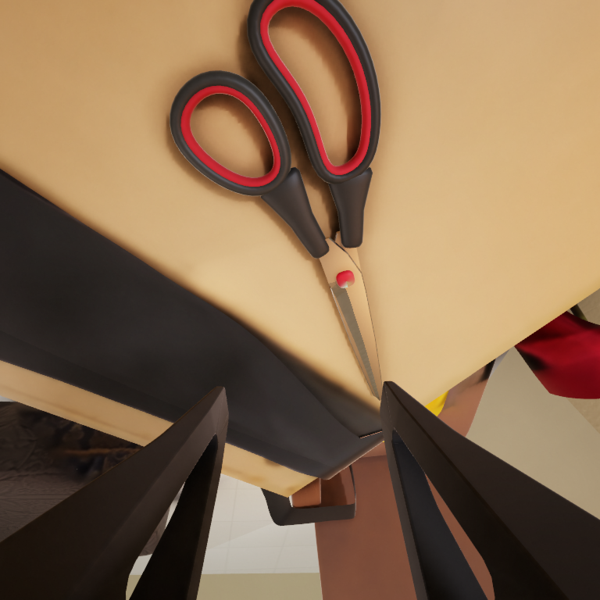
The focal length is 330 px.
What forward advance puts the fingertips level with pixel [262, 79]?
[a] 7.8 centimetres [b] 3.9 centimetres [c] 2.0 centimetres
=> [a] 7.8 centimetres
left/right distance from the fingertips to the scissors located at [291, 190]
=> Left by 0.5 centimetres
What is the vertical displacement of the scissors located at [291, 190] from the gripper axis in the tool frame?
[a] down by 5.5 centimetres [b] up by 5.5 centimetres
=> [b] up by 5.5 centimetres
